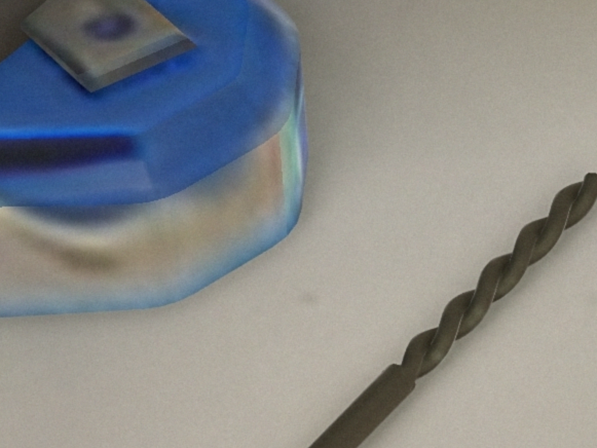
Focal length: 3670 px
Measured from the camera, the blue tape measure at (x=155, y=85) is 546 mm away.
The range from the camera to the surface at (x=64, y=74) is 548 mm.
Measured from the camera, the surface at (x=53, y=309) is 553 mm away.
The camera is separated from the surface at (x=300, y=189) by 565 mm.
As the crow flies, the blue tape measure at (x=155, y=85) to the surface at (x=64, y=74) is 14 mm.
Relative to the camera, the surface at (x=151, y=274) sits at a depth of 549 mm.
